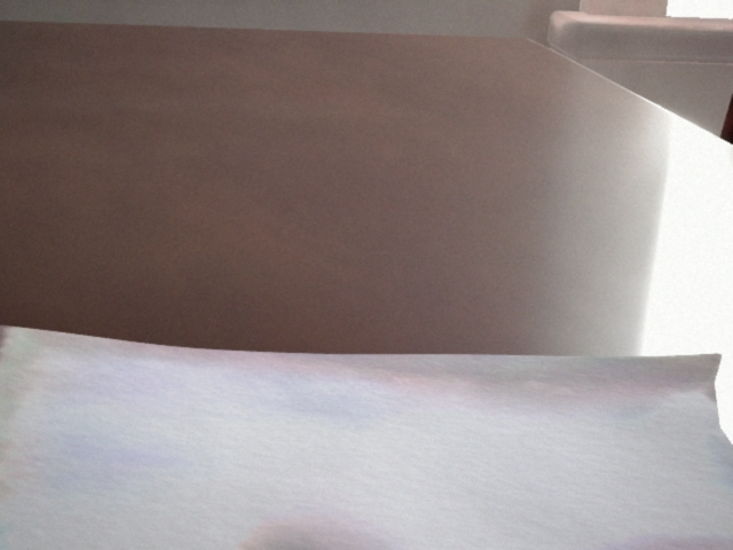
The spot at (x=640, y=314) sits 17.6 inches from the camera.
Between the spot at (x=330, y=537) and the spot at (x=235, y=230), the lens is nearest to the spot at (x=330, y=537).
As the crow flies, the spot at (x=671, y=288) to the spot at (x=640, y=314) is 1.1 inches.
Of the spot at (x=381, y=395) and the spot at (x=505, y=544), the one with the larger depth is the spot at (x=381, y=395).
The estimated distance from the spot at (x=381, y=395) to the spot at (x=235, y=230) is 5.0 inches.
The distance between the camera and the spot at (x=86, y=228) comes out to 18.8 inches.
